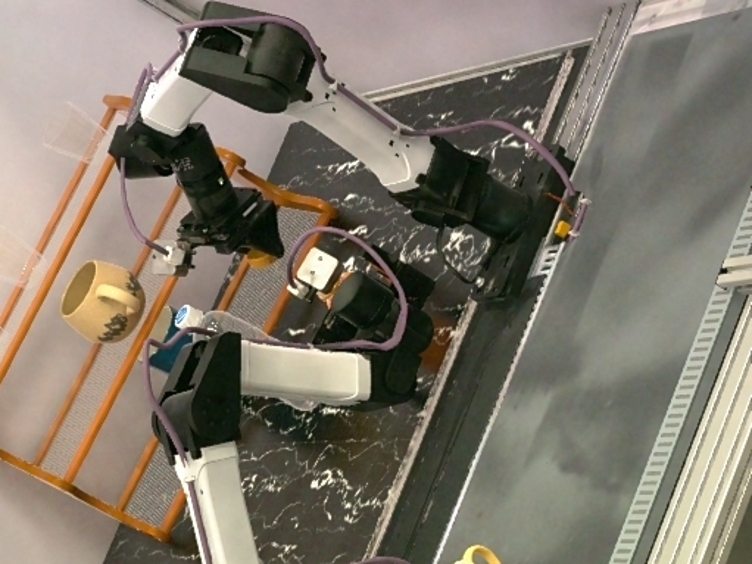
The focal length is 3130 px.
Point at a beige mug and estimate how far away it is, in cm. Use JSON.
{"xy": [106, 298], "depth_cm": 406.9}
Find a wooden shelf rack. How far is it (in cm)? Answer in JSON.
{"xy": [99, 373], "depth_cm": 414.7}
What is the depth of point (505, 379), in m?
3.54
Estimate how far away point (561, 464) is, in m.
3.35
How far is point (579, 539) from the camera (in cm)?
325.4
